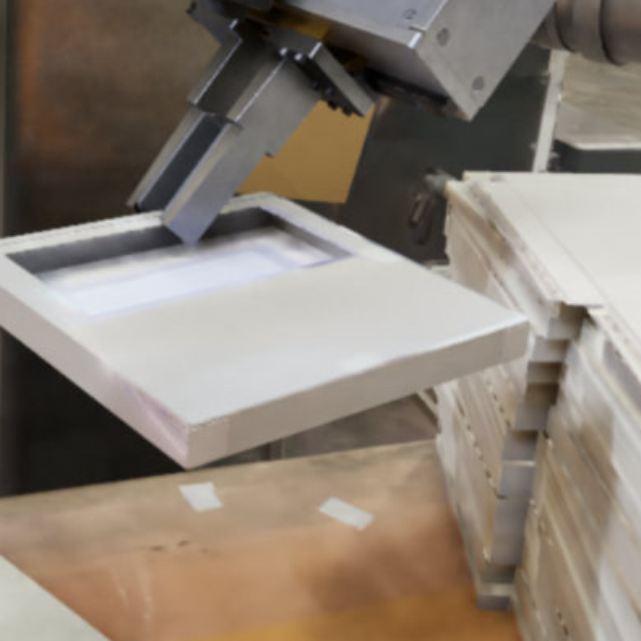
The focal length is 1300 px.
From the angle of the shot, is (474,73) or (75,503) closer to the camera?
(474,73)

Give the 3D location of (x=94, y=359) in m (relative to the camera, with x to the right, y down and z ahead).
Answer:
(-0.062, 0.011, 0.361)

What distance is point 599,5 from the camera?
76.6 cm

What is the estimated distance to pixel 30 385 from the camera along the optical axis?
86.6 cm

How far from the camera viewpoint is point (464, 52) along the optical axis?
0.423 meters

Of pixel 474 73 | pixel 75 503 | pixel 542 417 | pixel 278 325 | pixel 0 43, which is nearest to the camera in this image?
pixel 278 325

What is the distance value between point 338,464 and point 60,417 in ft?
1.030

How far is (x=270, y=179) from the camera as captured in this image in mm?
1922

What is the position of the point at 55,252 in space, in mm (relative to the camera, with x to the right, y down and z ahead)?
(-89, -23, 442)

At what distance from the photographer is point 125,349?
36.6 centimetres

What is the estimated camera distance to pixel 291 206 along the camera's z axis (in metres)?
0.487

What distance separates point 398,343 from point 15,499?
25.5 cm

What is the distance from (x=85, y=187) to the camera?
820 mm

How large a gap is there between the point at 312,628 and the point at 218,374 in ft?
0.629

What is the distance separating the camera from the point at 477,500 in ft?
1.829

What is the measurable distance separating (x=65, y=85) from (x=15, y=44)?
3.8cm
